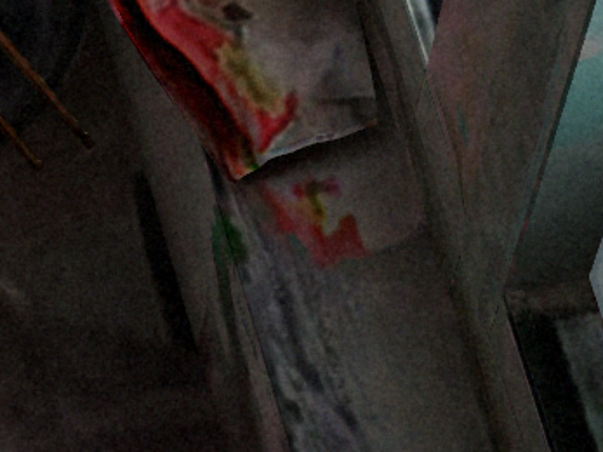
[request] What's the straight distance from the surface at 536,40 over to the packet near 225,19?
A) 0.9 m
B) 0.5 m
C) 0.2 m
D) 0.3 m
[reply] D) 0.3 m
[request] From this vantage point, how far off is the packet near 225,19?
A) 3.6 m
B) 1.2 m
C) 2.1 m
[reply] C) 2.1 m
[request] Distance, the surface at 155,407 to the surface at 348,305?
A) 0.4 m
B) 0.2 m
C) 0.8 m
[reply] B) 0.2 m
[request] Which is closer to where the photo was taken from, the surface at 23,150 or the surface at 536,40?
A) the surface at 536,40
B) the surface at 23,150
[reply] A) the surface at 536,40
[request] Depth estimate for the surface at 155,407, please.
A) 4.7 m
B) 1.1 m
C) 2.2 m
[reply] C) 2.2 m
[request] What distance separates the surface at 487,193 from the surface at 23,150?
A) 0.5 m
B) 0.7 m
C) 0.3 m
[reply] C) 0.3 m
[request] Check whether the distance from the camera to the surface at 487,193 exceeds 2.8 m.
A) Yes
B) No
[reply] B) No
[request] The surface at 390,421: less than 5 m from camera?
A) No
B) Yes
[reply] B) Yes
